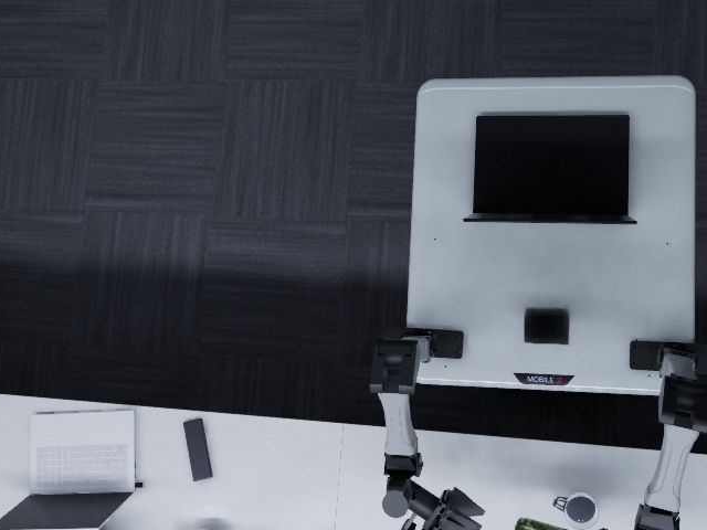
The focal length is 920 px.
> Depth to pixel (646, 117), please. No need to be exact. Don't use digits.
Seven feet
> Tell me if the dark grey glass cup located at (583, 510) is beyond 4.8 feet from the camera.
Yes
> If I'm looking through this camera, how far away is the dark grey block located at (190, 430)? No need to be exact. Don't use digits.
Eight feet
> What depth does the camera see pixel (463, 101) at? No need to be exact. Don't use digits.
Eight feet
> From the dark grey block located at (190, 430), how far is the dark grey glass cup located at (583, 510)? No need to be exact. Don't use digits.
Three feet
> the depth at pixel (655, 186)? No need to be exact. Don't use digits.
Seven feet
